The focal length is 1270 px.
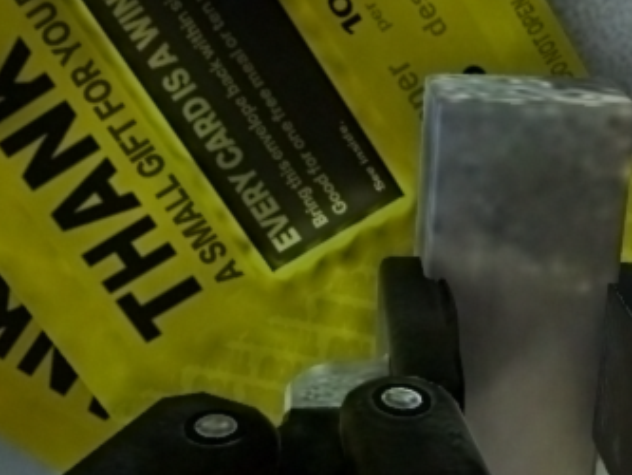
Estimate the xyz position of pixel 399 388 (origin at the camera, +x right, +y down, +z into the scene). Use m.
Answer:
(0.008, 0.015, 0.127)

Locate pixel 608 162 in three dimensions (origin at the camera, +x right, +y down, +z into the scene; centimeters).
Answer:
(3.6, -0.9, 15.5)

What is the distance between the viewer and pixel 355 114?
209mm

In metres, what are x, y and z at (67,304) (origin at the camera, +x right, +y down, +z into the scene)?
(-0.044, 0.012, 0.222)

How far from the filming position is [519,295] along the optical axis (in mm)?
161

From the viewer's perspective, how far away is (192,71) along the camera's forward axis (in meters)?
0.21

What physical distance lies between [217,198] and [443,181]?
0.222 feet

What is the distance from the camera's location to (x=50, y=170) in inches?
8.37

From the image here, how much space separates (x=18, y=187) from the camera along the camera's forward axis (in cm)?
21.4

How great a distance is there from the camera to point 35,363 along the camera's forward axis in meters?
0.23

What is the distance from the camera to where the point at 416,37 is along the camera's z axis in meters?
0.20

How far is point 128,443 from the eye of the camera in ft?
0.38

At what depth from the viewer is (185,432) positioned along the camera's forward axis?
0.12 m
